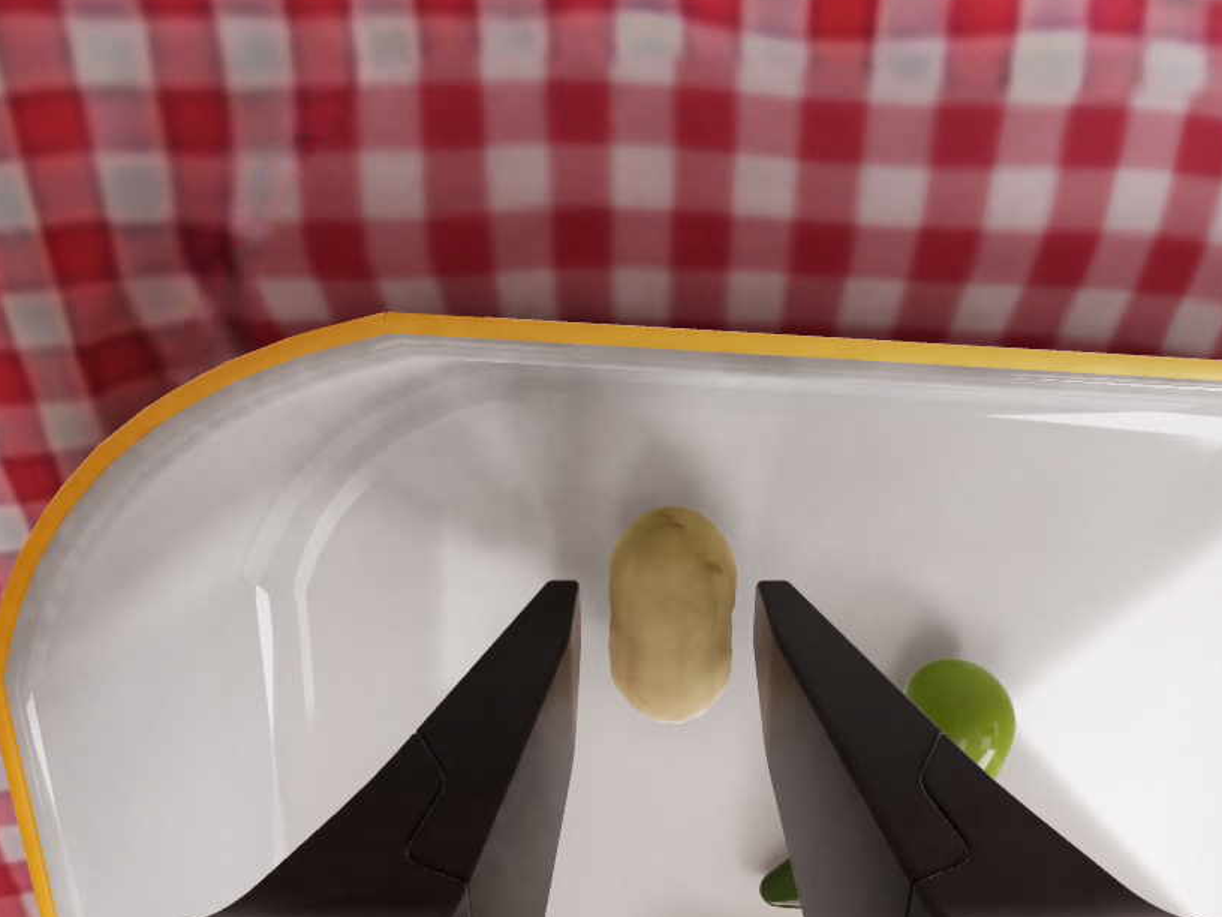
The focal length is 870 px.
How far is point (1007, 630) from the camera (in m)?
0.129
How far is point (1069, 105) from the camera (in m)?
0.103
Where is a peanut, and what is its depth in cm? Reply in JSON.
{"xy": [673, 658], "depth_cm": 10.9}
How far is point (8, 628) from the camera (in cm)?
8.6
